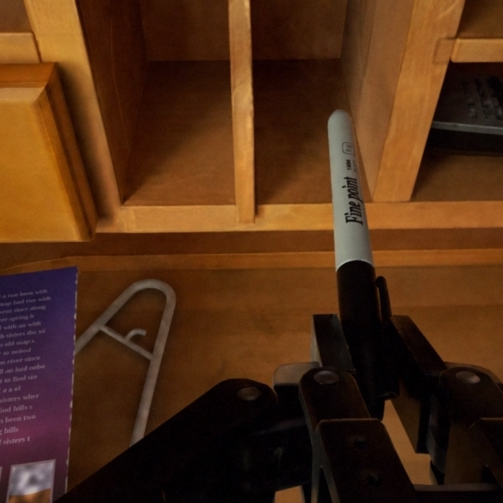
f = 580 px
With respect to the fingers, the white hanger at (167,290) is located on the left.
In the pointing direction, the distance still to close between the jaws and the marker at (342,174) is 52 millimeters.
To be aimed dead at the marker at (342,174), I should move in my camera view up.
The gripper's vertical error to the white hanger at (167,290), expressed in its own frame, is 74 millimeters down.
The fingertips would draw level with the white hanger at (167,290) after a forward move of 259 millimeters.
